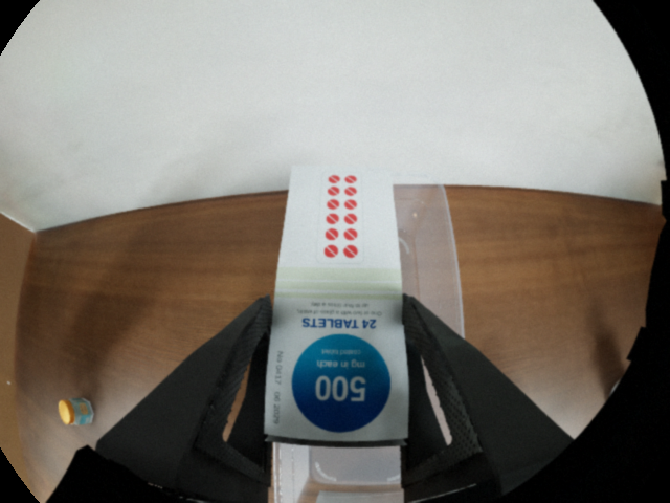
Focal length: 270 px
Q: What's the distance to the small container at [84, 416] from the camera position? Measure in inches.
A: 8.7 inches.
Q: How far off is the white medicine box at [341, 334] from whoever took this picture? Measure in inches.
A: 3.5 inches.
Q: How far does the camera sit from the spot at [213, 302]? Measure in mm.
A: 296 millimeters.
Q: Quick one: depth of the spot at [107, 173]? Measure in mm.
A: 265 millimeters.
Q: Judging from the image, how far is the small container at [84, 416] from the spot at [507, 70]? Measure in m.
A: 0.670 meters.
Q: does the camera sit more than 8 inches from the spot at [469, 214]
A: Yes.
